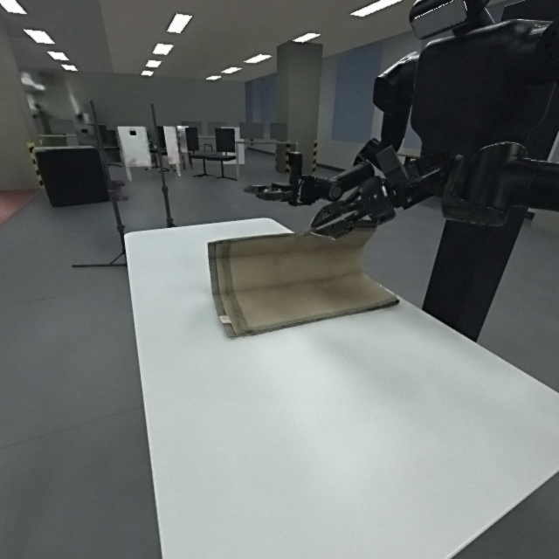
Q: Judging from the image, how far is the surface at x=162, y=231 from the brown towel @ x=306, y=281?
A: 0.663 m.
Q: From the camera's viewpoint, is the brown towel @ x=306, y=281 closer in than the surface at x=498, y=263?
A: Yes.
Q: Give me the depth of the surface at x=251, y=400.
A: 0.465 m.
Q: The surface at x=310, y=466 is how far from the camera?
A: 0.376 m.
Q: what depth is the surface at x=392, y=72 at
A: 0.875 m.
Q: Could you tell me how far apart the surface at x=392, y=72 and the surface at x=493, y=481 really are?
A: 0.979 m.
Q: Pick the farther one: the surface at x=162, y=231 or the surface at x=148, y=394.
A: The surface at x=162, y=231.
